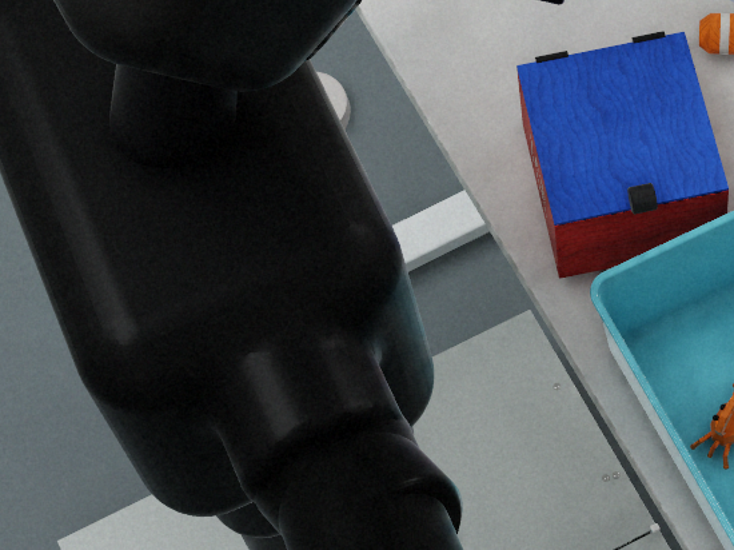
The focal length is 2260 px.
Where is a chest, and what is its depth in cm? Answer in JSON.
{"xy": [593, 144], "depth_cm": 167.0}
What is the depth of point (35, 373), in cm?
253.7
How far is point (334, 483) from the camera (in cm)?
122.3
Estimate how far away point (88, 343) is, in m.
1.269
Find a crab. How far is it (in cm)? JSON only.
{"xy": [723, 426], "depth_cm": 161.1}
